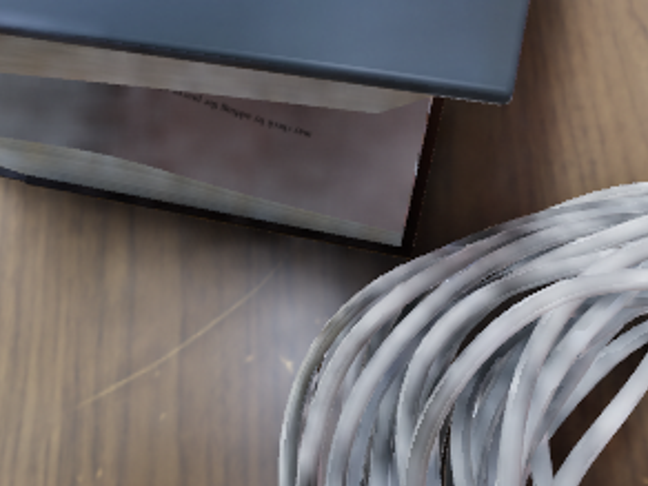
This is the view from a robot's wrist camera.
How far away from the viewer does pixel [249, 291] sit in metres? 0.145 m.
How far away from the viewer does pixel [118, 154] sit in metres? 0.125 m.
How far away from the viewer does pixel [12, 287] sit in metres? 0.163 m.
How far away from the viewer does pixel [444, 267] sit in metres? 0.094 m.
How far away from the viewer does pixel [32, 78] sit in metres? 0.138 m.
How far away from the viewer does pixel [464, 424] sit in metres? 0.081 m.
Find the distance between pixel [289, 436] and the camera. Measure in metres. 0.098 m.
